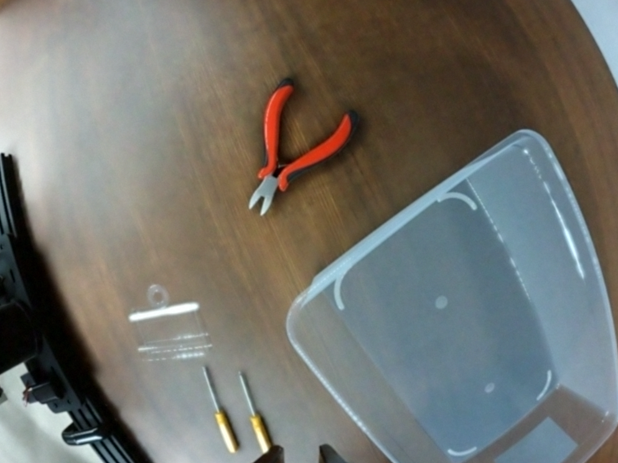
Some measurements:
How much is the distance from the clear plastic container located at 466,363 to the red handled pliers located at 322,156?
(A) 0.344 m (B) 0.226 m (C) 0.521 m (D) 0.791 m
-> (B)
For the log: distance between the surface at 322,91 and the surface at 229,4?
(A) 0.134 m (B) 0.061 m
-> (A)
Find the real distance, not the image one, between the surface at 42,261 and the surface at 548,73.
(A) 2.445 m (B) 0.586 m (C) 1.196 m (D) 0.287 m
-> (B)
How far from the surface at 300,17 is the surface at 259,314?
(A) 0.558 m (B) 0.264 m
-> (B)
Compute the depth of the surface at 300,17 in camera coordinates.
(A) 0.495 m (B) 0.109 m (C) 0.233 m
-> (C)
